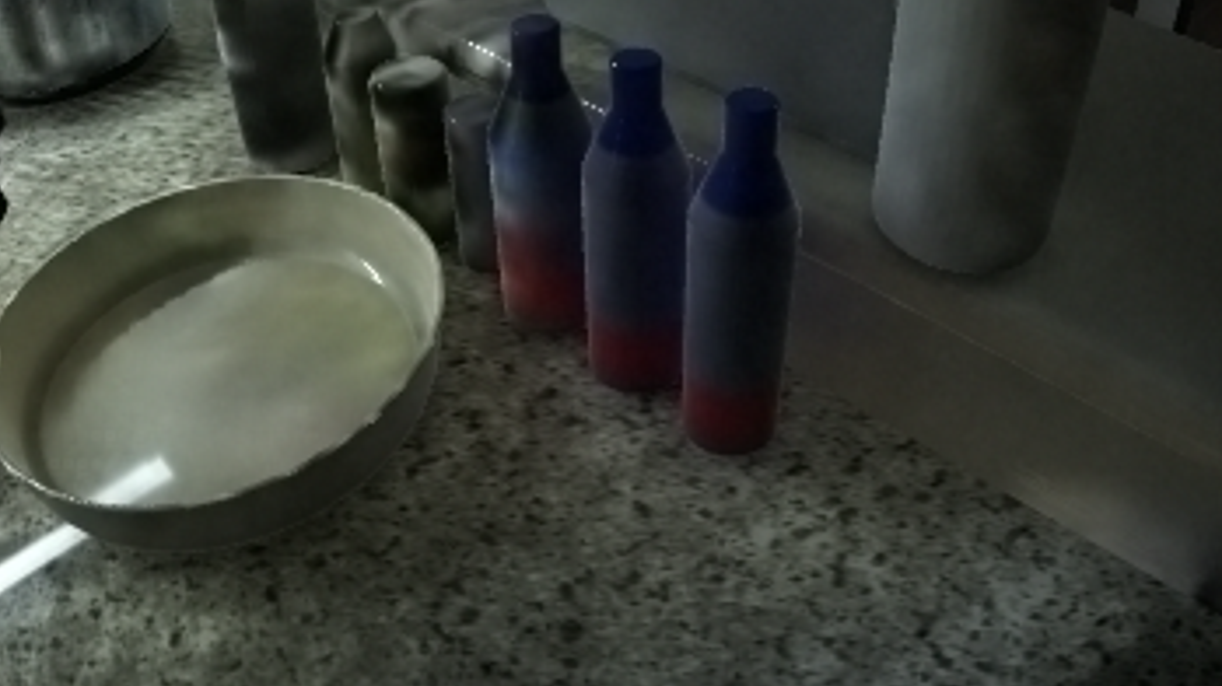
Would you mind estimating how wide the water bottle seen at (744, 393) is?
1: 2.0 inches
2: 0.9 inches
1: 2.0 inches
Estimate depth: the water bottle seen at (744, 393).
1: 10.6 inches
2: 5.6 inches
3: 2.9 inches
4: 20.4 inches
4: 20.4 inches
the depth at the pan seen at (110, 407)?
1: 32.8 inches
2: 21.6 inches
2: 21.6 inches
